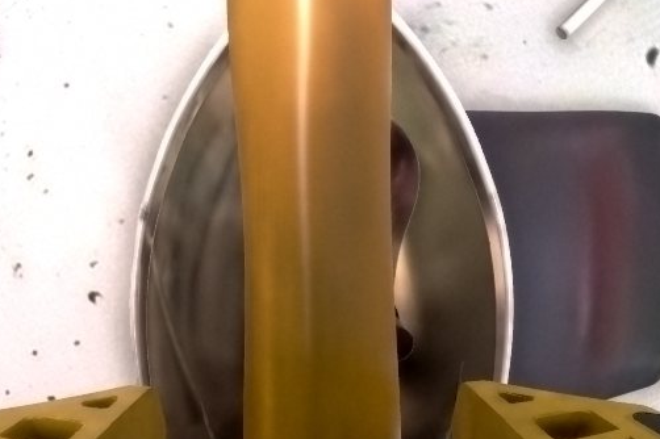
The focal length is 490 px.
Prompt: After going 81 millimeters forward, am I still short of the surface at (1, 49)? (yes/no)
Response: Yes.

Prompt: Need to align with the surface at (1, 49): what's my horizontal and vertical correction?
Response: Left: 134 millimeters / up: 72 millimeters.

